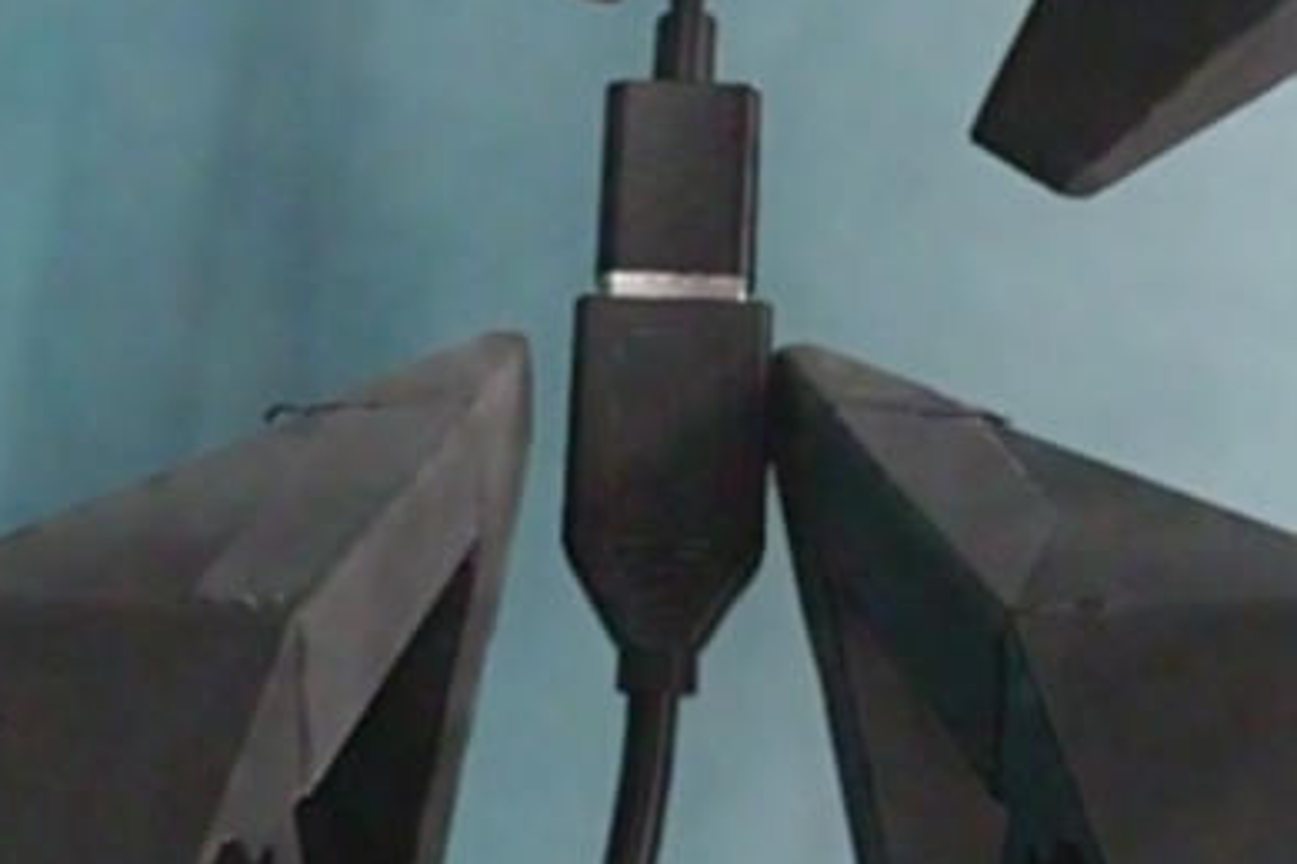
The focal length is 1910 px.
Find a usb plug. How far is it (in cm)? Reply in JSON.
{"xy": [671, 138], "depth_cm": 16.5}
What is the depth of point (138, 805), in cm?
8.4
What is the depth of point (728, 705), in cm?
20.3
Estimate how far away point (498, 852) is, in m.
0.193
